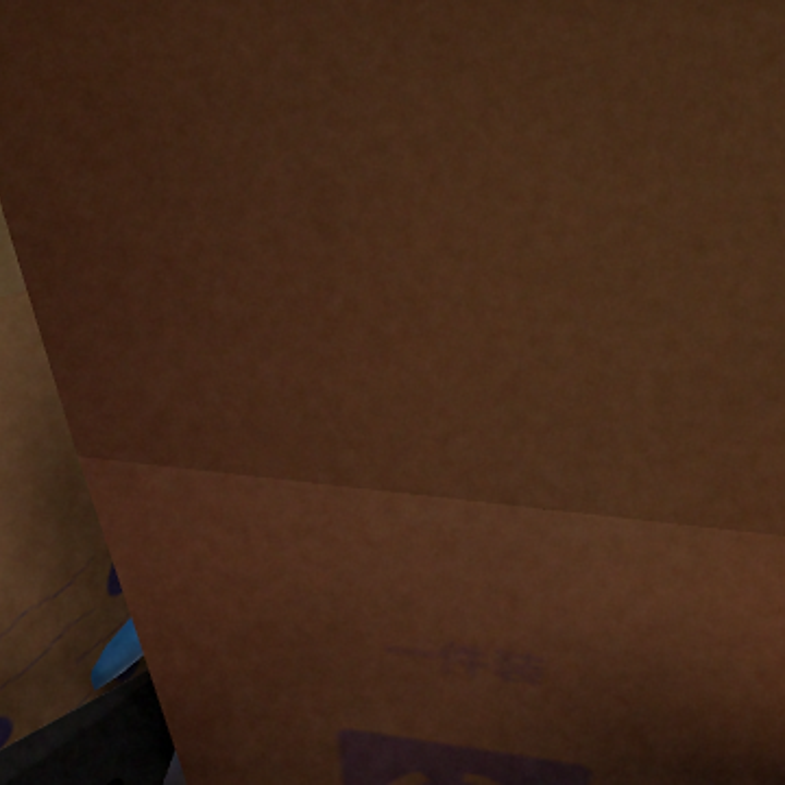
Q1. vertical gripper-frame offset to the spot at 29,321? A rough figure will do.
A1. 6 cm up.

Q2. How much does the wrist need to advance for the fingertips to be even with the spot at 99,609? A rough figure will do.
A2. Around 3 cm.

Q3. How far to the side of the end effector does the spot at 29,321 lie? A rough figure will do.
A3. 8 cm left.

